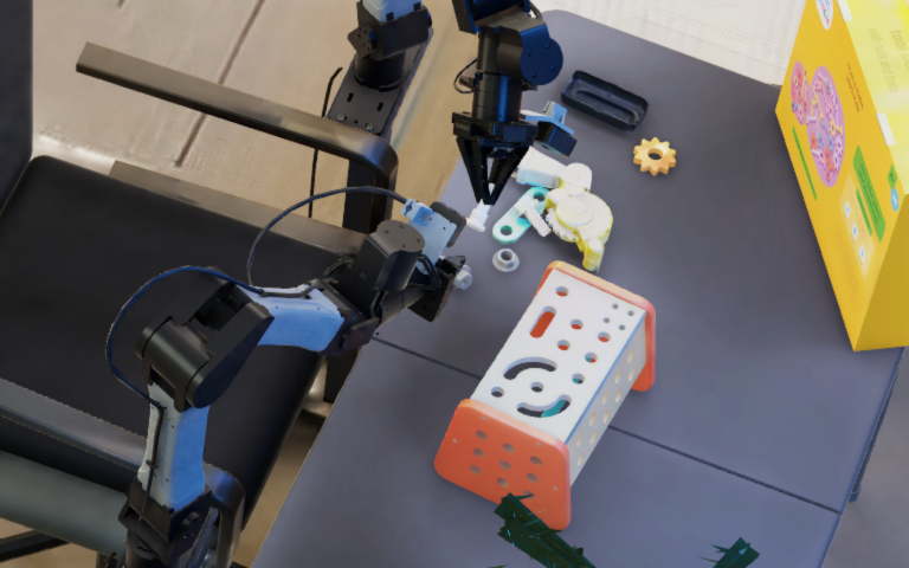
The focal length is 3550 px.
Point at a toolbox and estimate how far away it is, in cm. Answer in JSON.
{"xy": [591, 344], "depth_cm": 411.1}
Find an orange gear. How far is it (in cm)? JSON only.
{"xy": [646, 148], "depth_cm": 449.0}
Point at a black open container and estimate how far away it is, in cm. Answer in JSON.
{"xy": [592, 89], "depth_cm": 454.3}
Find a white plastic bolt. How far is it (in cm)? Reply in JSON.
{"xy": [540, 225], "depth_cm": 438.8}
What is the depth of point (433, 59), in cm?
548.2
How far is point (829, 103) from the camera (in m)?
4.346
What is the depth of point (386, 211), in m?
4.505
